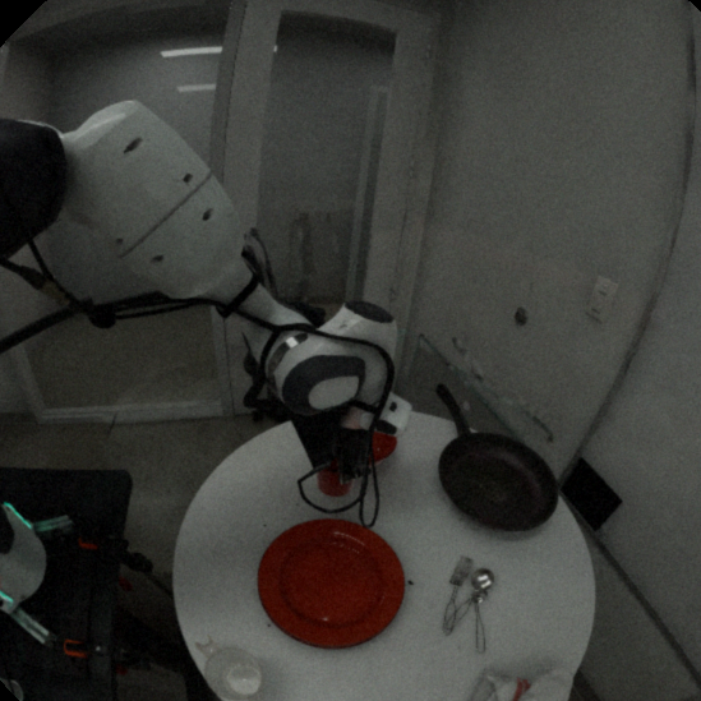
Question: Which one's further back, the black frying pan at (503,496) or the red plate at (326,570)?
A) the black frying pan B) the red plate
Answer: A)

Question: For this photo, is the point at (162,663) or the clear plastic measuring cup at (241,674) closer to the camera?
A) the clear plastic measuring cup at (241,674) B) the point at (162,663)
Answer: A)

Question: Which is farther out, the point at (198,433) or the point at (188,471)?
A) the point at (198,433) B) the point at (188,471)
Answer: A)

Question: Distance, the red plate at (326,570) to the black frying pan at (503,496)?
A) 46.0 cm B) 96.4 cm C) 10.5 cm D) 22.0 cm
Answer: A)

Question: Can you tell if the point at (542,147) is closer to the camera than the point at (203,553)?
A) No B) Yes
Answer: A)

Question: Given 400 cm, is the point at (438,257) nearer the camera than that?
A) No B) Yes
Answer: B)

Question: So how far away from us is the point at (530,617) in this picture?
A) 73.0 cm B) 24.1 cm C) 127.0 cm D) 42.0 cm
Answer: D)

Question: The point at (162,663) from the point at (198,433), distance?
A) 138.9 cm B) 71.0 cm C) 18.5 cm D) 36.3 cm
Answer: A)

